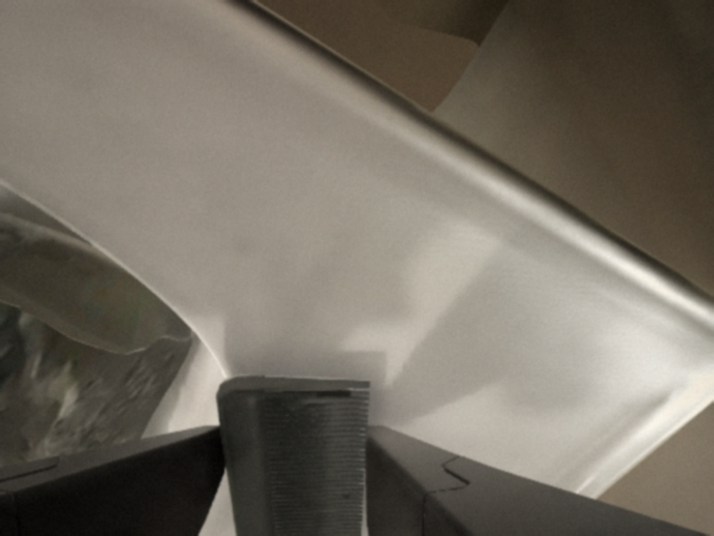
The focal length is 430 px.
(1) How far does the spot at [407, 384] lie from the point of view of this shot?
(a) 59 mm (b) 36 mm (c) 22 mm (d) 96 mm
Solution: (d)
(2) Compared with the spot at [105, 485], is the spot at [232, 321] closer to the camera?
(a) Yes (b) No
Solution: (b)
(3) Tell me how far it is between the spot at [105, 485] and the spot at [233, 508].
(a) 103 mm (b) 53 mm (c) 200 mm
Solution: (b)
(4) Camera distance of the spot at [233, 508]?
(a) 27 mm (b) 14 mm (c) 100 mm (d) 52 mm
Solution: (c)
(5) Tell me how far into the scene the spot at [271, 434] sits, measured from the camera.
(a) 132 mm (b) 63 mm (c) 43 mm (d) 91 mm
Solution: (d)
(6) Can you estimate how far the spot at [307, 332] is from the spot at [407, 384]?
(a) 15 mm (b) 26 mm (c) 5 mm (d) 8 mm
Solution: (b)
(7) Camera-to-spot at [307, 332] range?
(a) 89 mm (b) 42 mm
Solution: (a)
